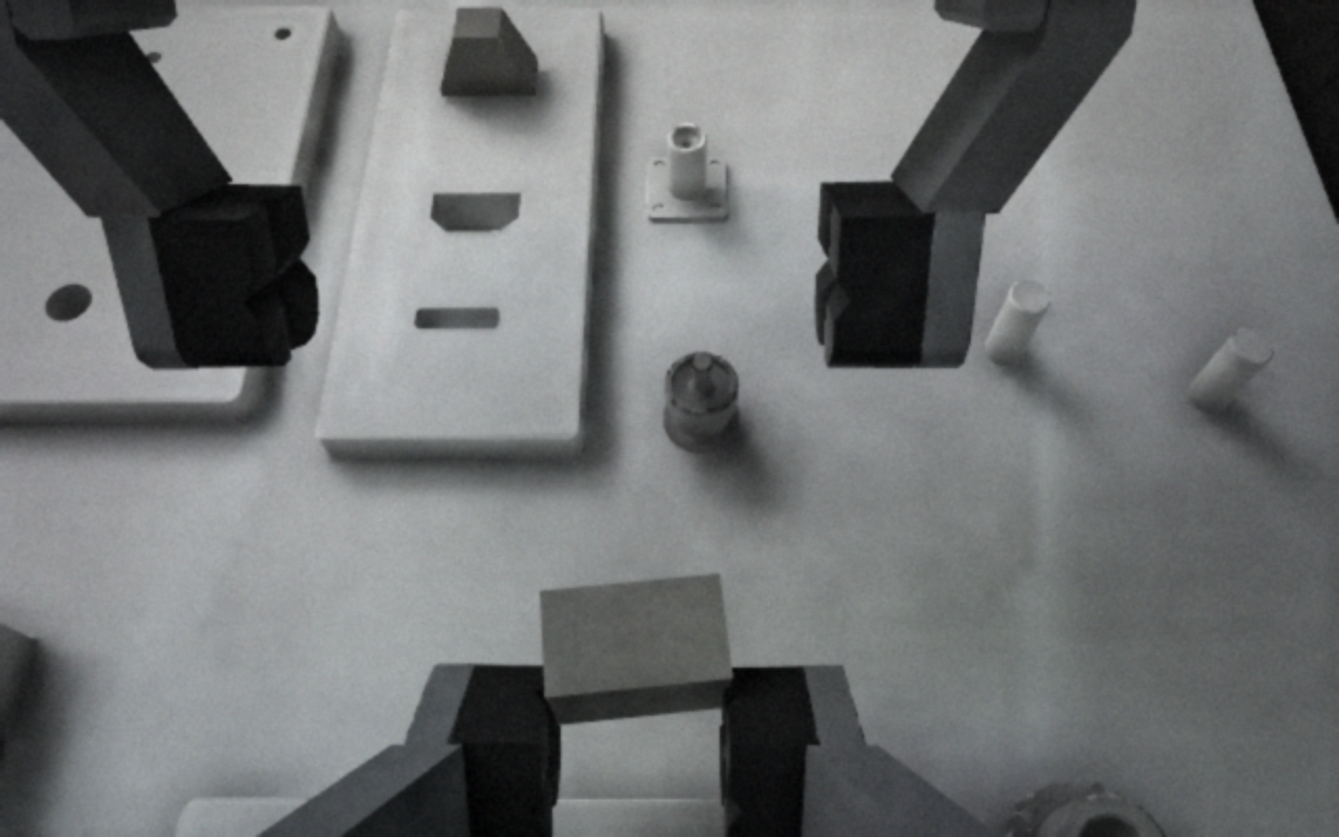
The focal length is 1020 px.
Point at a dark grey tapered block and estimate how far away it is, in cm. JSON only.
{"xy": [484, 63], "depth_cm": 22.2}
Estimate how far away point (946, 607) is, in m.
0.181
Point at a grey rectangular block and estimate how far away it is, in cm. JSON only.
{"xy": [616, 655], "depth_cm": 11.4}
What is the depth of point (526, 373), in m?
0.196
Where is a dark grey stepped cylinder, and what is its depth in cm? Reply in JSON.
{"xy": [687, 419], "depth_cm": 18.6}
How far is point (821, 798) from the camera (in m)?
0.106
